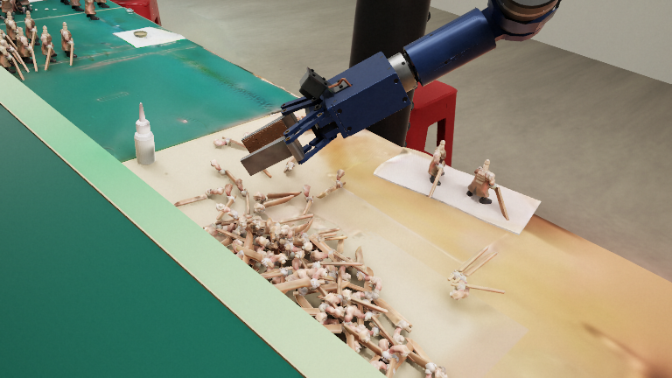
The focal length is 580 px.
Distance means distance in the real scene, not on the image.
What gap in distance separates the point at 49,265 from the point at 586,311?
0.524 m

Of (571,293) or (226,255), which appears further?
(571,293)

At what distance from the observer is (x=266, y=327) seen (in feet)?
1.409

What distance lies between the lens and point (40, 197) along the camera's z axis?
0.544m

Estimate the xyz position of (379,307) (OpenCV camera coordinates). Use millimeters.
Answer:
(42, 116, 564)

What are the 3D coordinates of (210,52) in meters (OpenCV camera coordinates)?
(-0.250, -0.271, 1.147)

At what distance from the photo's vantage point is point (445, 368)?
0.516 metres

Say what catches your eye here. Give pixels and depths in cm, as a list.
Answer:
- white glue bottle (145,140): 75.0 cm
- white paper sheet (162,36): 119.4 cm

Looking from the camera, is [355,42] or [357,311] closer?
[357,311]

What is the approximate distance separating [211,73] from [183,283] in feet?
2.193

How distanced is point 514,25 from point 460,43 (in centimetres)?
5.7

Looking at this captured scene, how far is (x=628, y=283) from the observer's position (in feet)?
2.158

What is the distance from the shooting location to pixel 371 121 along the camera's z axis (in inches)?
24.10

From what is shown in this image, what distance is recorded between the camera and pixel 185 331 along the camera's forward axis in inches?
16.66

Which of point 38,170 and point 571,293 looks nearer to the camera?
point 38,170

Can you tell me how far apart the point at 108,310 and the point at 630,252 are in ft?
6.378

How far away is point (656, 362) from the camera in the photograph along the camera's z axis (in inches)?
22.05

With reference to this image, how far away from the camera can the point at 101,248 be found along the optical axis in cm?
49.1
